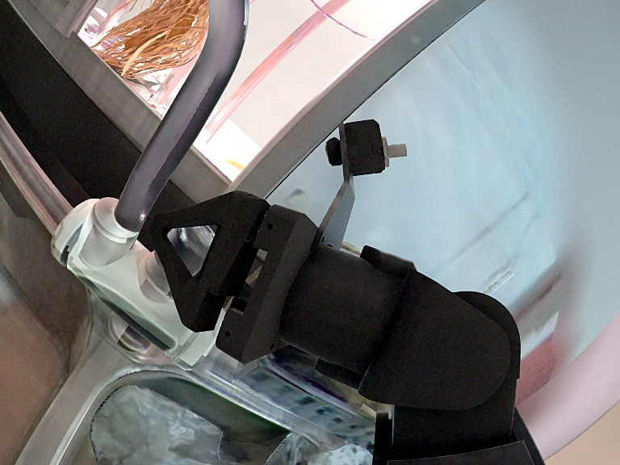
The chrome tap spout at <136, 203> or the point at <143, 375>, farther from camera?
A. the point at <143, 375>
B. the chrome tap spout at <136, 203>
A
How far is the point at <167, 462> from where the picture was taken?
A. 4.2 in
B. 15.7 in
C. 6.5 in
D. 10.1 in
C
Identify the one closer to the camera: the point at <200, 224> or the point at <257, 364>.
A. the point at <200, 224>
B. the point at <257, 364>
A
